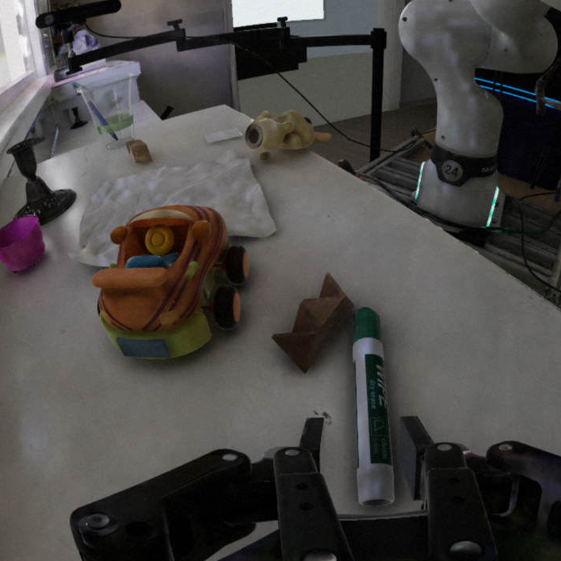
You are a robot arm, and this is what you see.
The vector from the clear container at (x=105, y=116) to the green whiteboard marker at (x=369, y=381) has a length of 537 mm.
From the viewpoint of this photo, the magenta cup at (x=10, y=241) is 331 mm away.
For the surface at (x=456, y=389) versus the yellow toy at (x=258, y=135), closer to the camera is the surface at (x=456, y=389).
